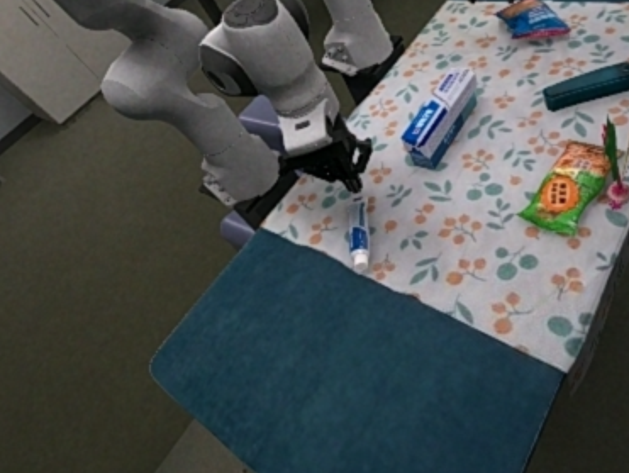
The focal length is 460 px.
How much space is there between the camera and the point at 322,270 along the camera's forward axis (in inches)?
35.65

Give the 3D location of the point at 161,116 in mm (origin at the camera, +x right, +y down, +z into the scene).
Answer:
(-278, -226, 924)

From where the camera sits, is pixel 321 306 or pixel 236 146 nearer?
pixel 321 306

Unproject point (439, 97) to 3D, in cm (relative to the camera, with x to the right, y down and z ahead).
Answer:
(25.9, -28.6, 91.1)

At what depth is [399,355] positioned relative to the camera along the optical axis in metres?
0.727

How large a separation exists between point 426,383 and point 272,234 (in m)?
0.491

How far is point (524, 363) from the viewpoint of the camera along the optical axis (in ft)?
2.052

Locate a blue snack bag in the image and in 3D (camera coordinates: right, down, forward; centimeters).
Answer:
[528, 19], at (51.2, -52.3, 102.3)

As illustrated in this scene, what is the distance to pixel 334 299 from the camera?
2.794ft

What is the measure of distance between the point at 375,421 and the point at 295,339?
217 millimetres

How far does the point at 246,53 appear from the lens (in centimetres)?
59.0

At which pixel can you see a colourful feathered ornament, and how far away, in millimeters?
(614, 194), 695 millimeters

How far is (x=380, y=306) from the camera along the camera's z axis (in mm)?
797

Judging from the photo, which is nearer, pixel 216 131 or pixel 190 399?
pixel 190 399

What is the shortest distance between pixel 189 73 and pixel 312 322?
1.753 feet

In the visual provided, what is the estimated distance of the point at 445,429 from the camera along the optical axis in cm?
62.9

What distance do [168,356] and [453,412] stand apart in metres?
0.570

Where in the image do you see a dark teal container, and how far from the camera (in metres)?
[572,87], 0.841 metres

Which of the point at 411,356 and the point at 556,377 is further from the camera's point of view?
the point at 411,356

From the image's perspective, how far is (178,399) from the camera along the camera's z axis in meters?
0.883
